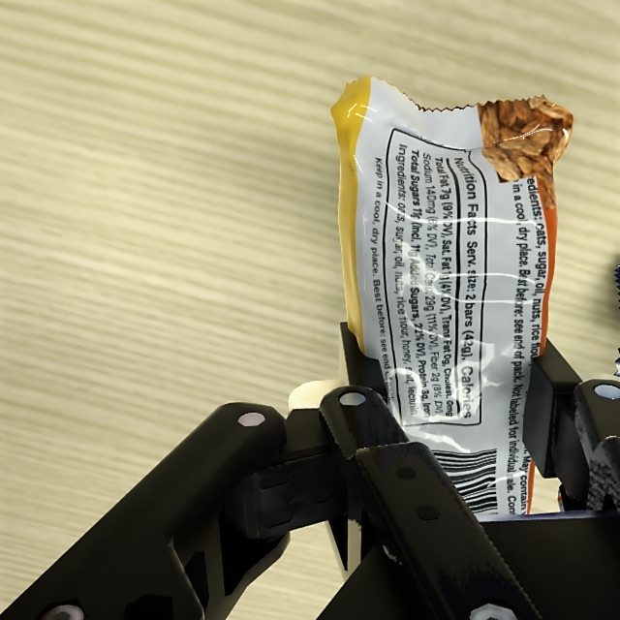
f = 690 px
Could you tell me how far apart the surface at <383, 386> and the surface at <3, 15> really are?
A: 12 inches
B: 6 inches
B: 6 inches
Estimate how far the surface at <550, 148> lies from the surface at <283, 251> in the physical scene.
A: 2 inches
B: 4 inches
B: 4 inches
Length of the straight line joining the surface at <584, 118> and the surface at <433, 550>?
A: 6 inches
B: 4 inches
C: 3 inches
A: 6 inches
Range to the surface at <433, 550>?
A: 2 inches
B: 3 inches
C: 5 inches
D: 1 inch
B: 3 inches
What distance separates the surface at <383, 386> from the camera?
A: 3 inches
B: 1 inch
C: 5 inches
C: 5 inches
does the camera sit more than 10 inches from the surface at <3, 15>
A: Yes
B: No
B: No
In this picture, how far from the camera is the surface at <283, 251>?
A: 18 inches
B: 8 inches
B: 8 inches
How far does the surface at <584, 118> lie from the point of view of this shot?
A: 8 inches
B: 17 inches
A: 8 inches
